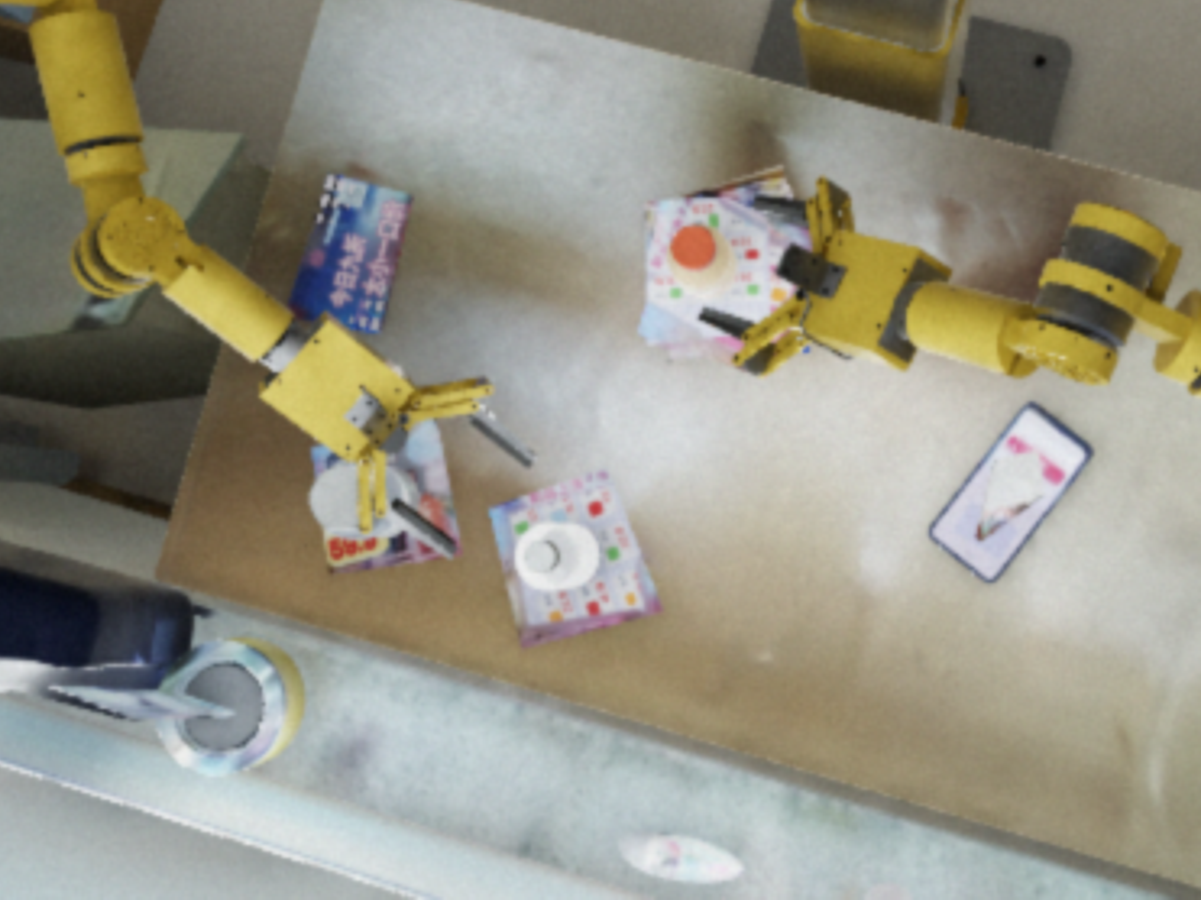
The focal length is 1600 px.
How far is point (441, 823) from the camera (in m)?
1.318
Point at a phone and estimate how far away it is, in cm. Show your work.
Pixel: (988, 558)
Opposite edges: (958, 559), (1063, 424)
Size in the image = sqrt((1063 - 958)^2 + (559 - 424)^2) = 171 px
Actual size: about 16.0 cm
Depth = focal length * actual size / size in the image = 1600 * 16.0 / 171 = 149.7 cm
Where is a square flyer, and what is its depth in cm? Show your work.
Pixel: (594, 493)
Opposite edges: (546, 488), (593, 631)
Size in the image = sqrt((593 - 546)^2 + (631 - 488)^2) = 151 px
Actual size: about 14.1 cm
Depth = focal length * actual size / size in the image = 1600 * 14.1 / 151 = 149.4 cm
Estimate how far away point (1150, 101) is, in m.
2.304
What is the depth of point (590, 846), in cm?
130.8
